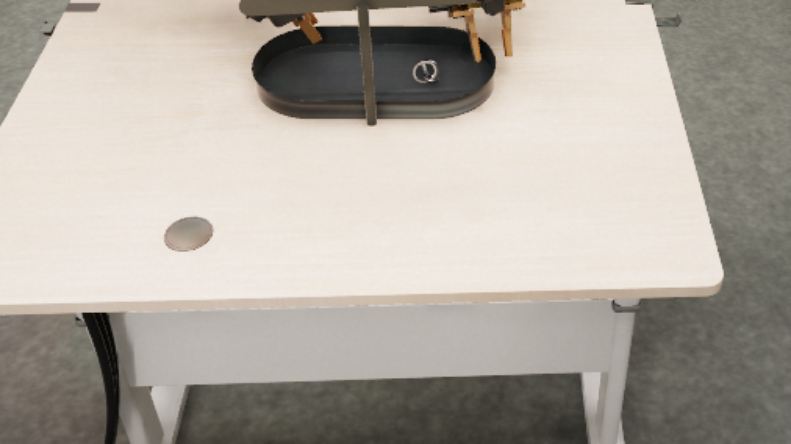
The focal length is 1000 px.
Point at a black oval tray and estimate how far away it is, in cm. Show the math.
Location: (321, 88)
Edges: (254, 57), (489, 45)
Apparent span = √((489 − 254)² + (57 − 45)²) = 235 px
Actual span ≈ 29.5 cm
Depth = focal length × actual span / apparent span = 1000 × 29.5 / 235 = 125.5 cm
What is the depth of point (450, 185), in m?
1.114
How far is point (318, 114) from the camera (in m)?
1.187
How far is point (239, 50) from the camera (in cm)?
129.6
